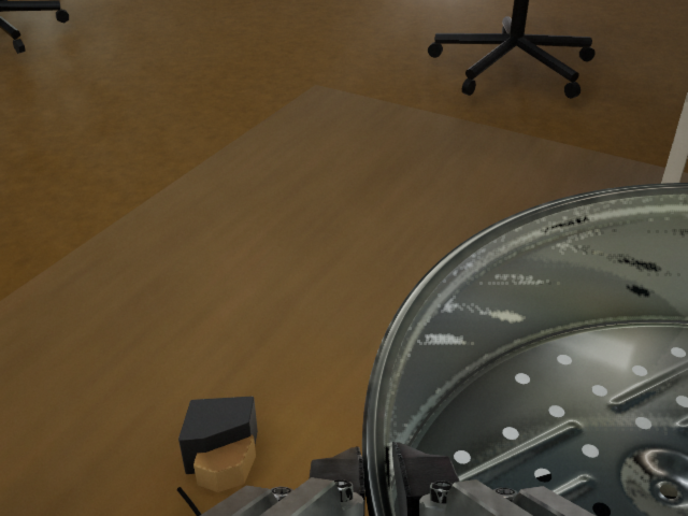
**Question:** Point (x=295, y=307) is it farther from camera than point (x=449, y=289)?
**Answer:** yes

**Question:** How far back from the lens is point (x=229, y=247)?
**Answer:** about 6.6 ft

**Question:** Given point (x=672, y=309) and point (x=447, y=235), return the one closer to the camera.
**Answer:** point (x=672, y=309)

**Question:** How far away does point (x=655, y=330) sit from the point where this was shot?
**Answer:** about 1.2 ft

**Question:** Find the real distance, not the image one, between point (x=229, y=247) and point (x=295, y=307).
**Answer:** about 1.0 ft

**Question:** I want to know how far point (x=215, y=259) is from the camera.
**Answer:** about 6.5 ft

